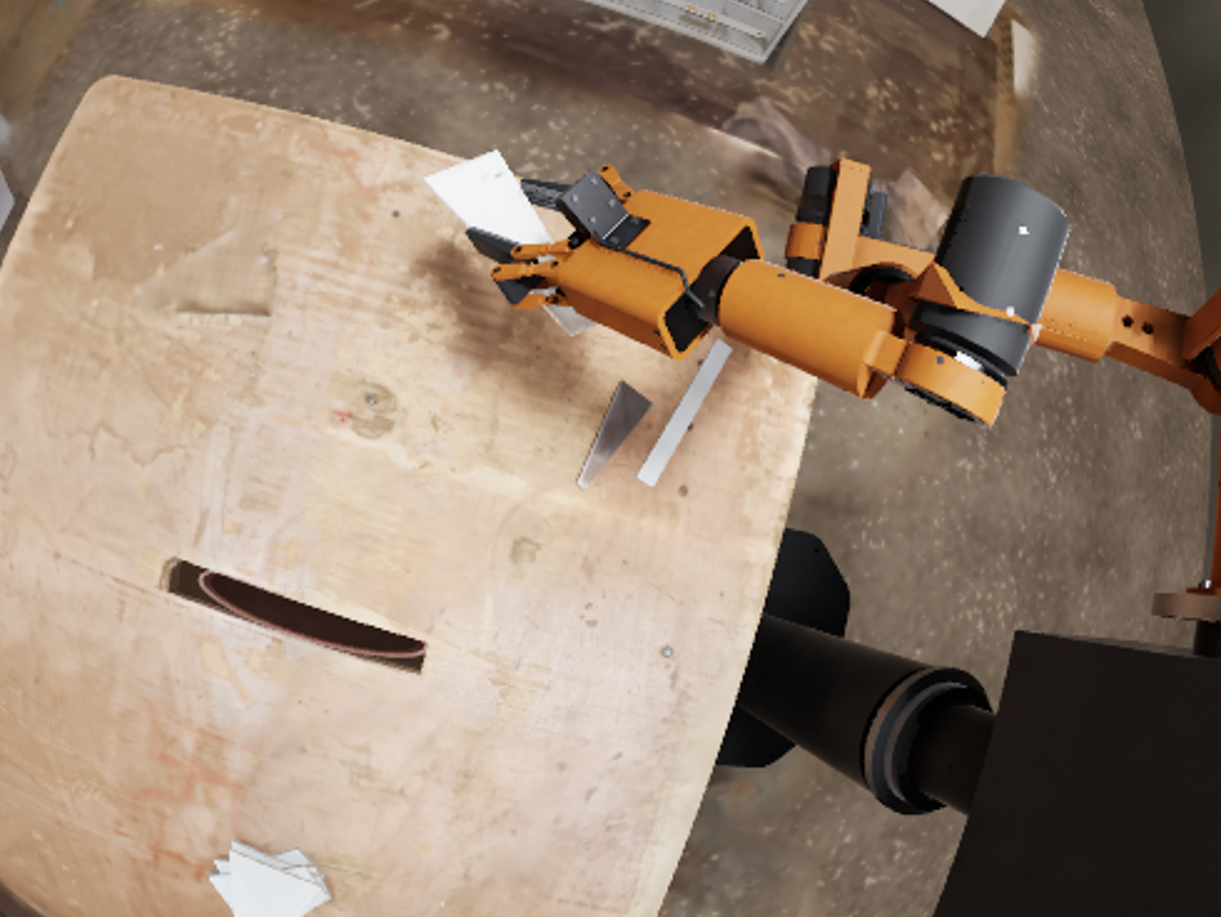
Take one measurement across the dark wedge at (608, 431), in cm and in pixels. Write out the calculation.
Actual size ≈ 11.9 cm
Edges: (575, 483), (636, 391)
Size in the image = √((636 - 575)² + (483 - 391)²) = 110 px
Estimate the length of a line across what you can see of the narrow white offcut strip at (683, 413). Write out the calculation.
Actual size ≈ 18.6 cm
Edges: (643, 483), (724, 344)
Size in the image = √((724 - 643)² + (483 - 344)²) = 161 px
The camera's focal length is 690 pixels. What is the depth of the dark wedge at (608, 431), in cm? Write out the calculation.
Distance from the camera = focal length · actual size / size in the image = 690 · 11.9 / 110 = 74.6 cm
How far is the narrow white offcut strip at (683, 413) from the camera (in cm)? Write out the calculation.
Distance from the camera = focal length · actual size / size in the image = 690 · 18.6 / 161 = 79.7 cm
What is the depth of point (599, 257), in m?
0.373
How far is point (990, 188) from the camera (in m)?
0.230
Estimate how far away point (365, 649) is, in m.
0.673
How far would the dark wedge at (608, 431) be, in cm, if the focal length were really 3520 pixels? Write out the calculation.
Distance from the camera = focal length · actual size / size in the image = 3520 · 11.9 / 110 = 380.8 cm
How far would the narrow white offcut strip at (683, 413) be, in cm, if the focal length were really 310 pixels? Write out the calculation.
Distance from the camera = focal length · actual size / size in the image = 310 · 18.6 / 161 = 35.8 cm
